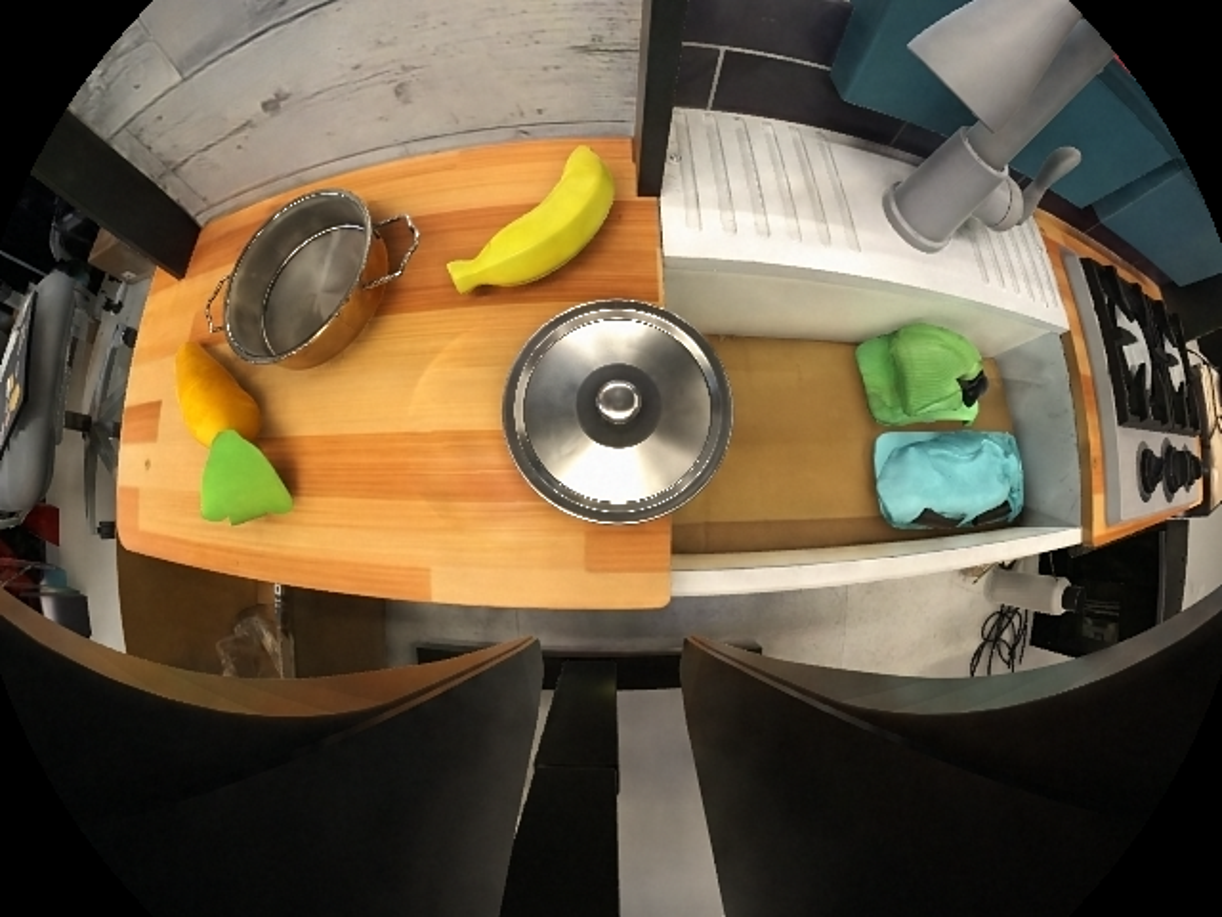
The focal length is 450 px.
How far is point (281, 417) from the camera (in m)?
0.190
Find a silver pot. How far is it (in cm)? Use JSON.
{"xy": [331, 274], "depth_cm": 19.6}
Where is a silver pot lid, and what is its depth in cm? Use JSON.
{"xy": [610, 438], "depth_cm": 18.4}
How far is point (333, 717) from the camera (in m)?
0.022
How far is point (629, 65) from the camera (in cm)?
15.5
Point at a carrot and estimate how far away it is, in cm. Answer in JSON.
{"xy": [210, 421], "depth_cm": 15.4}
